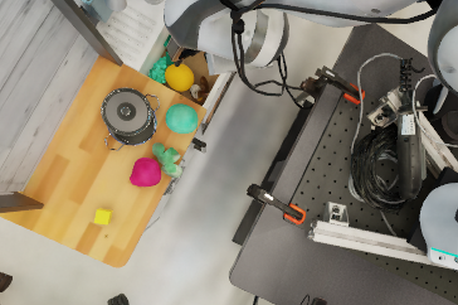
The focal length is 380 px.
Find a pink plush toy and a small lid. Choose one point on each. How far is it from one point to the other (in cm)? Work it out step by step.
Pink plush toy: at (145, 174), depth ≈ 77.5 cm
Small lid: at (132, 110), depth ≈ 77.5 cm
Offset across the image ≈ 13.5 cm
Depth offset = 77.5 - 77.5 = 0.0 cm
Distance = √(offset across the image² + depth offset²) = √(13.5² + 0.0²) = 13.5 cm
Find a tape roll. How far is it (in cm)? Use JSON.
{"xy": [449, 135], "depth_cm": 77.6}
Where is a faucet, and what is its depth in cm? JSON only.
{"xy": [116, 4], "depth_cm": 66.1}
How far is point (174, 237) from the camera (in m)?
1.391
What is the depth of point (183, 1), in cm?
48.9
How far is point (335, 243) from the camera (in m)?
0.710
